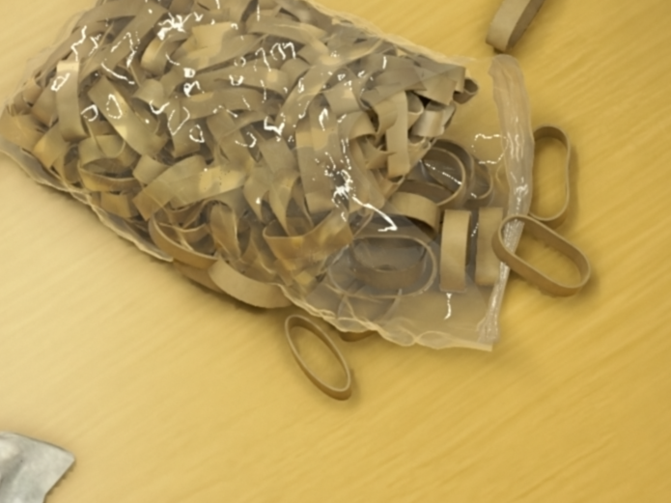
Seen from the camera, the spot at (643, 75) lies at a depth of 1.3 m.
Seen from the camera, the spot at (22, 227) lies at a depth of 1.3 m.
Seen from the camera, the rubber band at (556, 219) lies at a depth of 1.3 m.
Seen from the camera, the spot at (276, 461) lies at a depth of 1.3 m.
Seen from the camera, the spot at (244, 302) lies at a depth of 1.3 m.
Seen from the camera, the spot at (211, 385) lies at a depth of 1.3 m.
